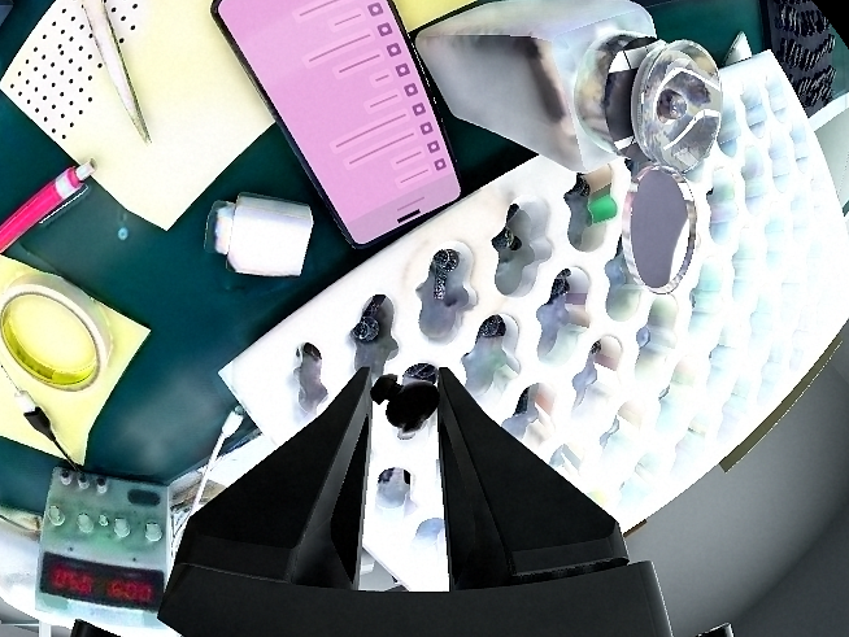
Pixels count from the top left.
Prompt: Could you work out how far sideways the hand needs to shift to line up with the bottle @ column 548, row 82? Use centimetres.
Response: right by 4.2 cm

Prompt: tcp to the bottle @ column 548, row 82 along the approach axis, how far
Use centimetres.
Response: about 2.9 cm

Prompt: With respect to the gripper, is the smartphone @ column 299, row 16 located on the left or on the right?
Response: left

